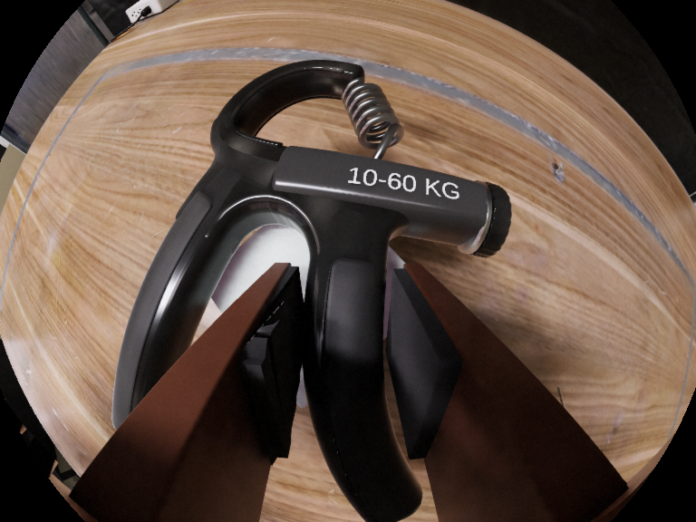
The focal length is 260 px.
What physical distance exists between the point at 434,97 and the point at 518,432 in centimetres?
20.4

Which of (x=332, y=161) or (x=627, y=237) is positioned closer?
(x=332, y=161)

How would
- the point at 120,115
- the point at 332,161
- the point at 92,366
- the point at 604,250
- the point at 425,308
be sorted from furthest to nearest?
the point at 120,115 > the point at 604,250 > the point at 92,366 > the point at 332,161 > the point at 425,308

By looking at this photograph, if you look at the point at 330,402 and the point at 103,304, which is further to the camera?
the point at 103,304

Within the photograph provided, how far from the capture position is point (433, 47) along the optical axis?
6.87 inches

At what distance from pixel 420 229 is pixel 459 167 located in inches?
4.16

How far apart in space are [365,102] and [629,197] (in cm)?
30.7

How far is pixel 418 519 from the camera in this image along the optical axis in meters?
0.095

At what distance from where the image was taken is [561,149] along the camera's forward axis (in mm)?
151

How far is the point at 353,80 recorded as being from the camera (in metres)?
0.072

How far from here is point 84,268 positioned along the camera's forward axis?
12.7 cm

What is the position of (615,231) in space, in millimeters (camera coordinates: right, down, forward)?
(240, -26, 136)

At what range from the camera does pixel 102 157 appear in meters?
0.150

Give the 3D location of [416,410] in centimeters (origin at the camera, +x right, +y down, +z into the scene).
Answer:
(1.1, 2.4, 3.5)

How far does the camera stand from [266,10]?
198mm

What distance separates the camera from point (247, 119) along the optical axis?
0.073 m

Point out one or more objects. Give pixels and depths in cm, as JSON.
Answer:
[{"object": "black grip strengthener", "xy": [315, 181], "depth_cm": 6.0}]

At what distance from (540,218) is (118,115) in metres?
0.400
